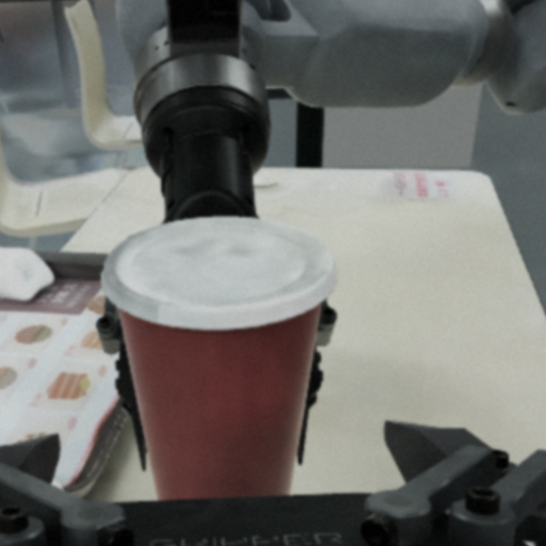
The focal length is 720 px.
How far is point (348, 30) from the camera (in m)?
0.461
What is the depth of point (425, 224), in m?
0.990
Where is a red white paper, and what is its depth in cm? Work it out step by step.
Pixel: (430, 180)
Edge pixels: (386, 184), (452, 186)
Size in the image = √((452 - 386)² + (186 - 184)²) = 66 px
Physical size ≈ 9.9 cm
Depth = focal length × physical size / size in the image = 720 × 9.9 / 66 = 108.0 cm
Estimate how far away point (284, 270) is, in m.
0.267
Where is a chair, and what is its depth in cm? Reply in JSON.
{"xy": [25, 217], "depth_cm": 202.3}
